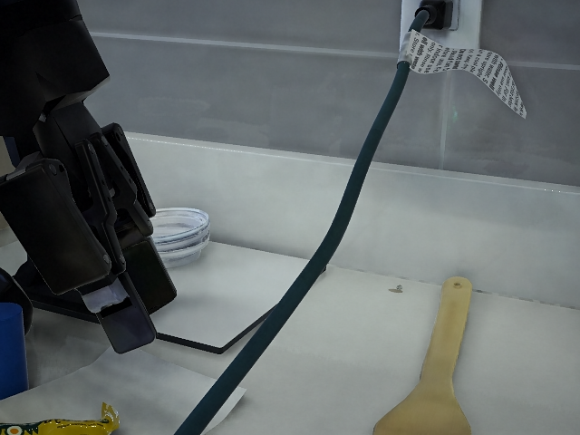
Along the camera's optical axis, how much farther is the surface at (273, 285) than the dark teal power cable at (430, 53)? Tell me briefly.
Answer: Close to 0.125 meters.
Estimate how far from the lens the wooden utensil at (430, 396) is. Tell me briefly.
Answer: Looks like 0.513 meters.
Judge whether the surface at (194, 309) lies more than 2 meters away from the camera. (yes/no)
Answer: No.
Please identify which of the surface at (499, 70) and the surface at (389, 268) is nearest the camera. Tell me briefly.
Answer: That would be the surface at (499, 70).
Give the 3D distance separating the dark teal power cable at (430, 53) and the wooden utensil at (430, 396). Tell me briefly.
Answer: Just about 0.245 meters.
